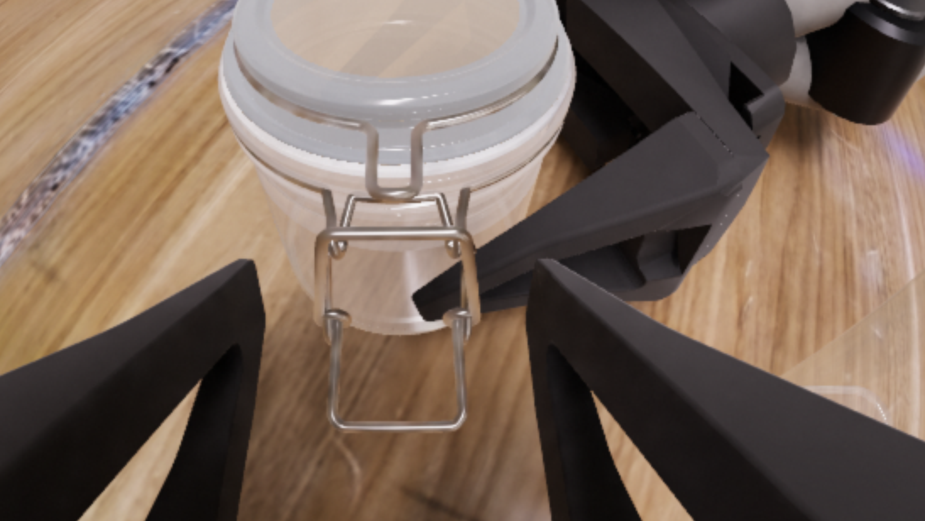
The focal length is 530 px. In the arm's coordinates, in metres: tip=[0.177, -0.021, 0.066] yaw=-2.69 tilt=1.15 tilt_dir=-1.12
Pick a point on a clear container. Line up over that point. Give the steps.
Clear container: at (426, 71)
Where the gripper would land: (400, 393)
Error right in the picture: about 0.005 m
Error up in the picture: about 0.031 m
Picture right, in the arm's axes = (cos(yaw), sin(yaw)) = (cos(-2.69), sin(-2.69)) = (-0.900, -0.436)
Picture up, in the arm's axes = (-sin(yaw), cos(yaw)) = (0.436, -0.900)
Move = error right * picture right + error up * picture up = 0.005 * (-0.900, -0.436) + 0.031 * (0.436, -0.900) = (0.009, -0.030) m
Target = tip + move = (0.177, -0.021) + (0.009, -0.030) = (0.186, -0.051) m
Length of the move = sqrt(0.009^2 + (-0.030)^2) = 0.031 m
Lined up already (within 0.02 m)? 0.031 >= 0.02, so no
